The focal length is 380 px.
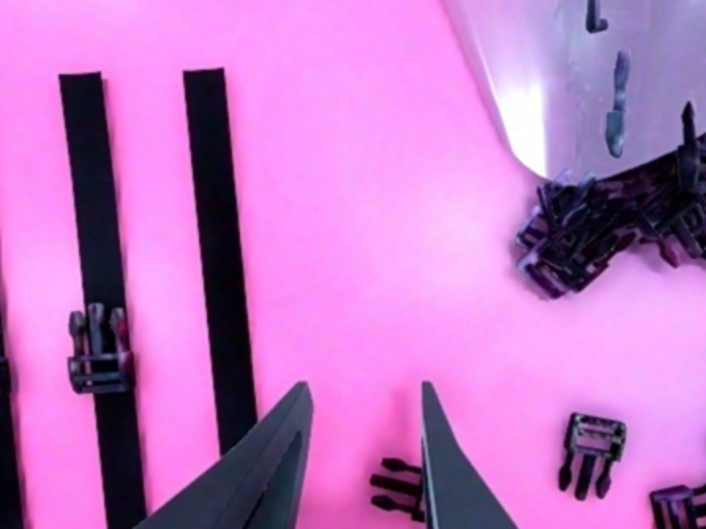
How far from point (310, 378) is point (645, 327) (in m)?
0.143

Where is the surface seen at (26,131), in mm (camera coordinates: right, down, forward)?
(-128, -49, 192)

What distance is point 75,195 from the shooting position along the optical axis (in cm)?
18.3

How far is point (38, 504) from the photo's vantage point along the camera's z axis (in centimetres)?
17.2

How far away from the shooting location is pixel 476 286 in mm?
155

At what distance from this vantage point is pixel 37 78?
19.4 centimetres

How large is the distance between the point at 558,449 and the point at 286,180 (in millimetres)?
160

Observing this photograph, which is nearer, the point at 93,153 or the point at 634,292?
the point at 634,292

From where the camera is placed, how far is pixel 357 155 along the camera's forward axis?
0.556ft

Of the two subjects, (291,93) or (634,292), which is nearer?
(634,292)

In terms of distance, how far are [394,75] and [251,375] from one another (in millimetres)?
137

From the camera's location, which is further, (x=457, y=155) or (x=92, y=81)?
(x=92, y=81)

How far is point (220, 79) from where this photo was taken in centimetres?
17.9

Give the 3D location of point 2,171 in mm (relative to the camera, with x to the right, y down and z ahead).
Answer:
(-138, -33, 192)

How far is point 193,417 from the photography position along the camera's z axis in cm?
16.7

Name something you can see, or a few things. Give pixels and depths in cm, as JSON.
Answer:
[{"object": "black plastic buckle", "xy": [586, 476], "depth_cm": 13.3}, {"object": "black strap", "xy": [236, 357], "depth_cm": 16.4}]

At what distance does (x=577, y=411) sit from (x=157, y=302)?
0.597 feet

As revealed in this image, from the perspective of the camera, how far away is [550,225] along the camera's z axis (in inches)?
5.37
